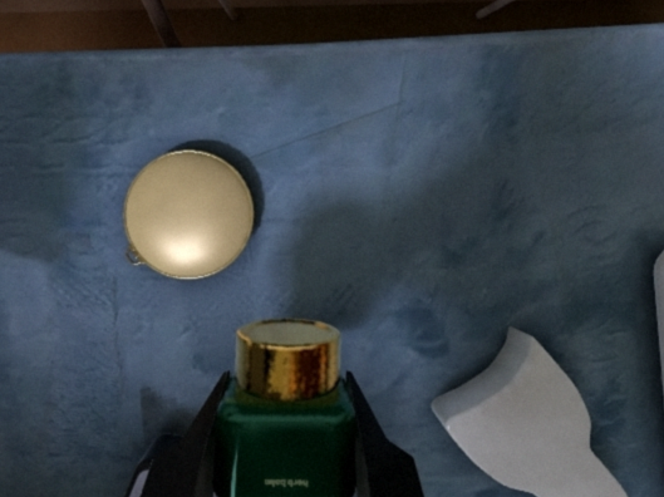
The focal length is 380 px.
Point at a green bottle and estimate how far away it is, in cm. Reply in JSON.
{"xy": [283, 467], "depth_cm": 9.7}
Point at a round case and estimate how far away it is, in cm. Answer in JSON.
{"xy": [191, 216], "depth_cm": 16.0}
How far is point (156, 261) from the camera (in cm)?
16.4
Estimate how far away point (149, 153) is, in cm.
17.9
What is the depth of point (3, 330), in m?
0.18
